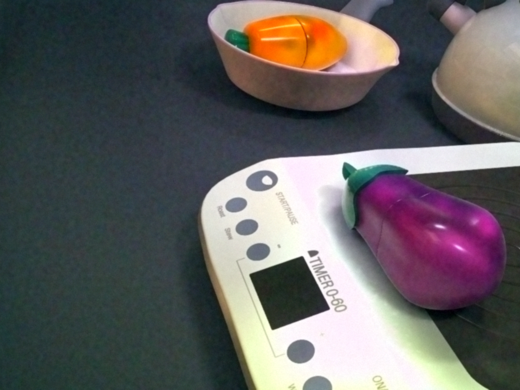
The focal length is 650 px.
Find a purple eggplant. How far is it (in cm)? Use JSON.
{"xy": [452, 260], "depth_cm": 19.9}
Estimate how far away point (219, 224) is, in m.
0.254
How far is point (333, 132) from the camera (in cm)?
37.7
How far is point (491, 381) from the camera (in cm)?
19.7
